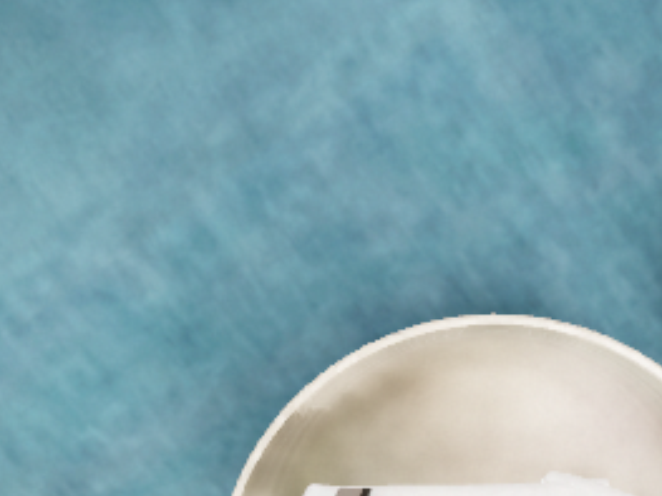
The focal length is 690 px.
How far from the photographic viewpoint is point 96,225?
21.6 centimetres

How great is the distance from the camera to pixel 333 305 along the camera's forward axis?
0.20 m

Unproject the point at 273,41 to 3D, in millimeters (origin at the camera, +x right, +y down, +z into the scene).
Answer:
(-14, -58, 203)

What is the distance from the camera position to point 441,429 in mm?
188

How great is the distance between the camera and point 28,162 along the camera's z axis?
0.720 ft

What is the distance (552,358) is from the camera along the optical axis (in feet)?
0.55

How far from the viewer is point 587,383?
0.17 meters

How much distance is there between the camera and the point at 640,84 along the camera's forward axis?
0.18 metres

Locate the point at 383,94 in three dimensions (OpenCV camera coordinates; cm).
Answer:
(1.7, -4.3, 19.7)

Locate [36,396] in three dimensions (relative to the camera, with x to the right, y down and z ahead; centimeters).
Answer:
(-8.1, 4.3, 22.2)

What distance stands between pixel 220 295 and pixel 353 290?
38mm

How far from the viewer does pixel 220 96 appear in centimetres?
20.7

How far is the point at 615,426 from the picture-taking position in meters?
0.17
